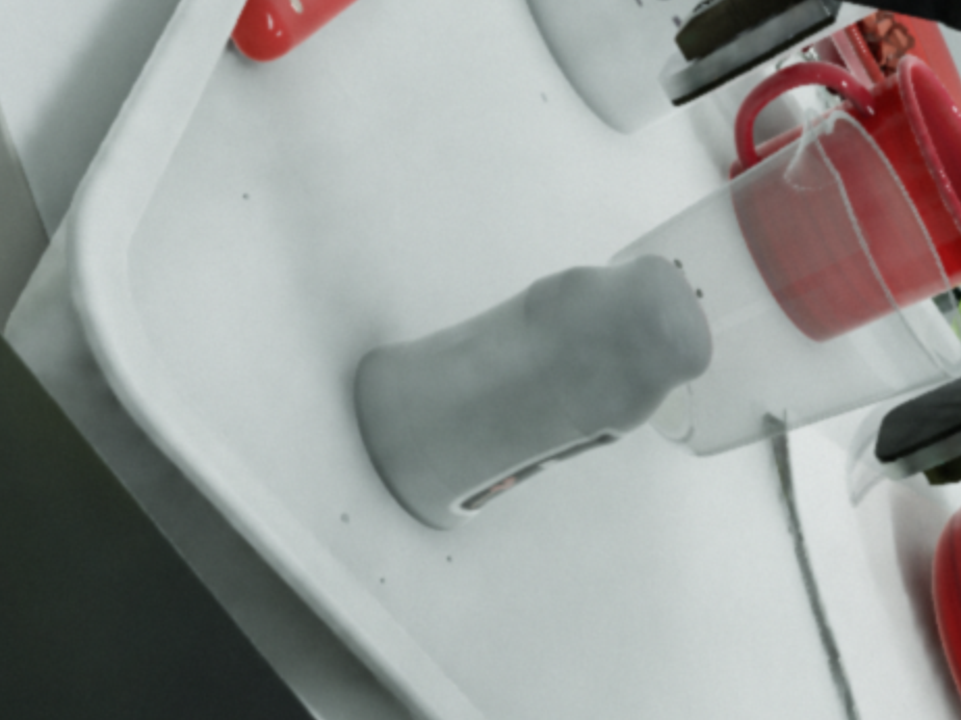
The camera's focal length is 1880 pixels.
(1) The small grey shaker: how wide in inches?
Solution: 1.4
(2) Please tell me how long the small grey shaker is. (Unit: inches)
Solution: 3.0
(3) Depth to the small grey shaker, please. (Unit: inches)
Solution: 15.3
